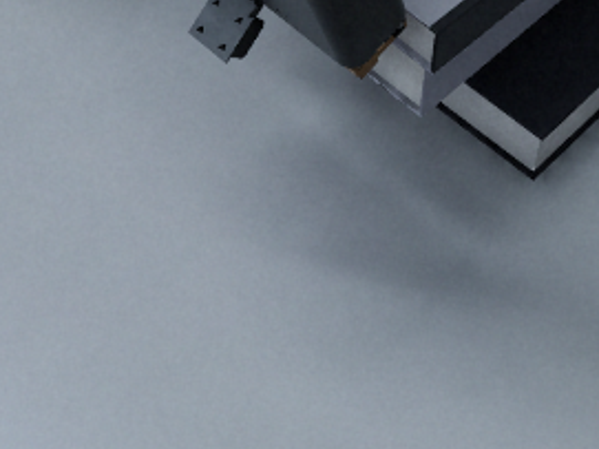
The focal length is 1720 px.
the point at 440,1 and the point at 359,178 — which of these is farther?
the point at 359,178

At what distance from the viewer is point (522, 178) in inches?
39.61

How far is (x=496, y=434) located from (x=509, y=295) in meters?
0.09

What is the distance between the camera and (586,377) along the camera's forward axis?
93.8 centimetres

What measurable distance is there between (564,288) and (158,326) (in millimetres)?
229

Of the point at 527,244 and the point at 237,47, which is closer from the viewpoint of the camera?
the point at 237,47

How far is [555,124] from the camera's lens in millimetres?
973

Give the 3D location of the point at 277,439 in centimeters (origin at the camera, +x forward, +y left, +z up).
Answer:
(91.7, 1.2, -11.4)

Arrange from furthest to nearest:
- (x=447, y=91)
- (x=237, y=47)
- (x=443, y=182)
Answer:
(x=443, y=182) > (x=447, y=91) > (x=237, y=47)

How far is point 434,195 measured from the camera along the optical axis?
1.00 meters

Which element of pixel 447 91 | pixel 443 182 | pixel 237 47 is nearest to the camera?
pixel 237 47

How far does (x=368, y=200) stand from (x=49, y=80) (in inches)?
8.15

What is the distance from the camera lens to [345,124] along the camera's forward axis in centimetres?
102.5

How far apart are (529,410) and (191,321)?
0.19 m

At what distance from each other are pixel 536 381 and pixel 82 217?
273 millimetres

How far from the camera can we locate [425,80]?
90.6 centimetres

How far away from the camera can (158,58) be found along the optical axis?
104.9 centimetres

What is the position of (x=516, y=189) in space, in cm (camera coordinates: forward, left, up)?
(100.2, -12.7, 2.1)

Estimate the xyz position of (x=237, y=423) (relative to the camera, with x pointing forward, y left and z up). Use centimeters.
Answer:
(92.2, 3.3, -10.6)

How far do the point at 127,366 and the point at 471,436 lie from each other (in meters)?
0.19

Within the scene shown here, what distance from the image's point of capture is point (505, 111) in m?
0.98

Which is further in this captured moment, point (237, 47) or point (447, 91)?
point (447, 91)

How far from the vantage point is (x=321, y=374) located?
937 mm
